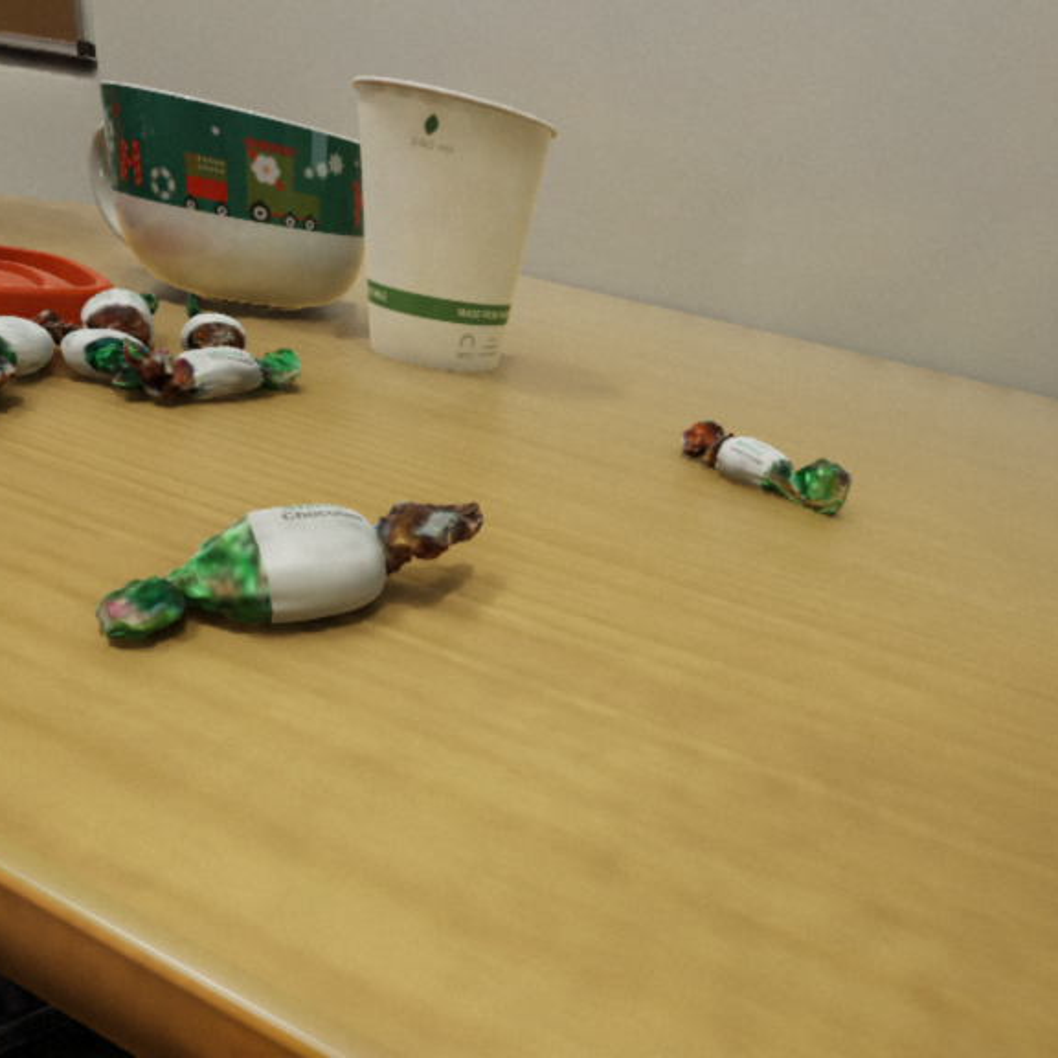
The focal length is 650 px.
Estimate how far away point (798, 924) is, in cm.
7.7
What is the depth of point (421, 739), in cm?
9.2
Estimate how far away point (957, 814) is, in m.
0.100
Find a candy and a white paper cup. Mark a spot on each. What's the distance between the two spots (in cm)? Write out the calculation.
Candy: pixel (329, 548), depth ≈ 10.9 cm
White paper cup: pixel (454, 151), depth ≈ 25.8 cm
Difference across the image ≈ 15.3 cm
Depth difference = 25.8 - 10.9 = 14.9 cm
Straight-line distance = sqrt(difference across the image^2 + depth difference^2) = sqrt(15.3^2 + 14.9^2) = 21.4 cm
